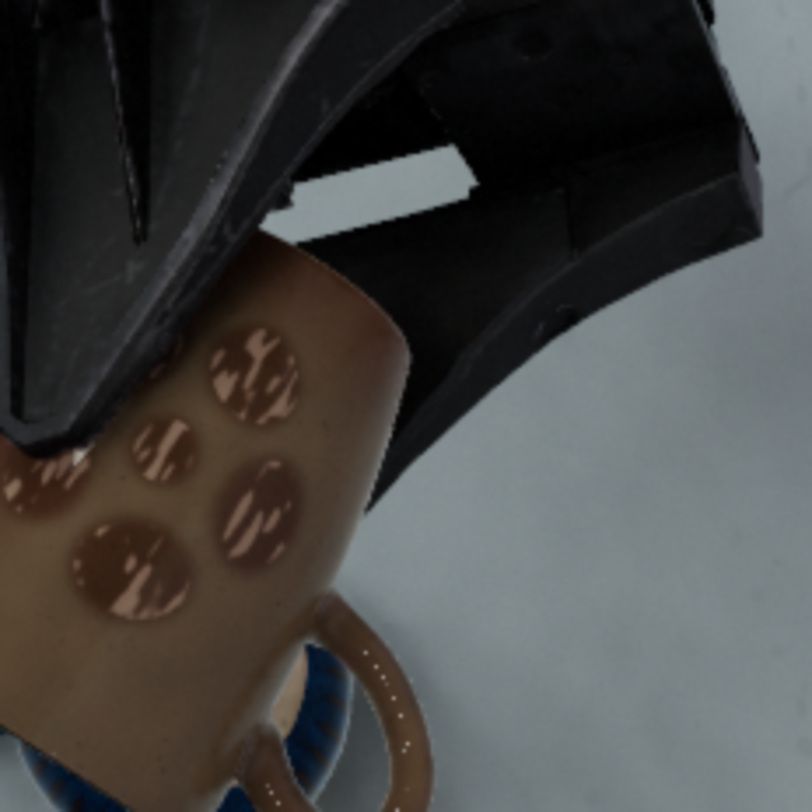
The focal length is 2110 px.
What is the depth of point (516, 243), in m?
0.373
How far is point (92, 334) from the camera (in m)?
0.315
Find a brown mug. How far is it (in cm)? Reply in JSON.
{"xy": [75, 586], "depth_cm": 30.6}
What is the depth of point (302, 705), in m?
0.502
